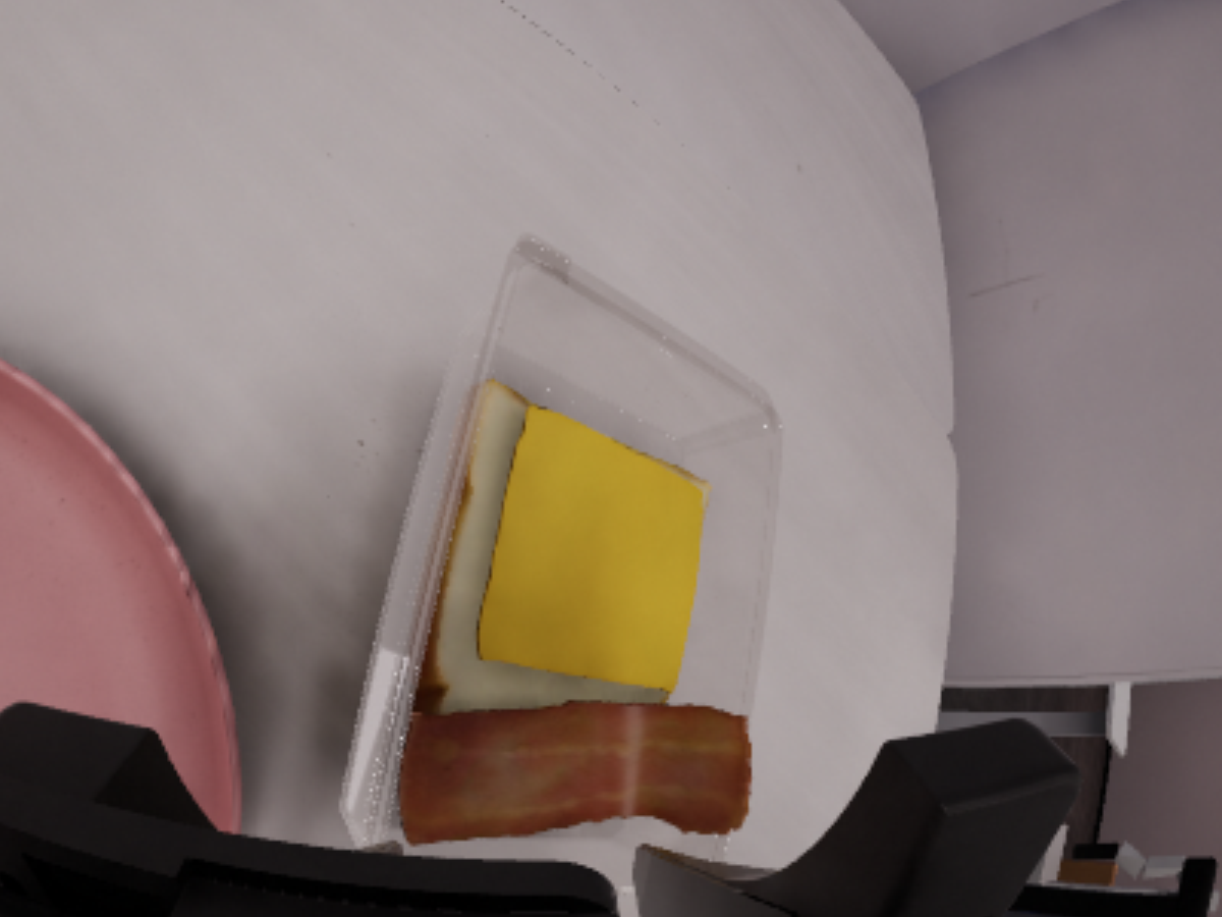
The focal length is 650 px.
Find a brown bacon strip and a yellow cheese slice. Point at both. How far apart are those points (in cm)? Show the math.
Brown bacon strip: at (585, 768), depth ≈ 20.7 cm
Yellow cheese slice: at (615, 515), depth ≈ 22.4 cm
Gap across the image ≈ 8.7 cm
Depth gap = 22.4 - 20.7 = 1.7 cm
Distance = √(gap across the image² + depth gap²) = √(8.7² + 1.7²) = 8.9 cm
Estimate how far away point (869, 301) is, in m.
0.45
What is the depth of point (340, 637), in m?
0.19
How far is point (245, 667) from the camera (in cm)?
17.5
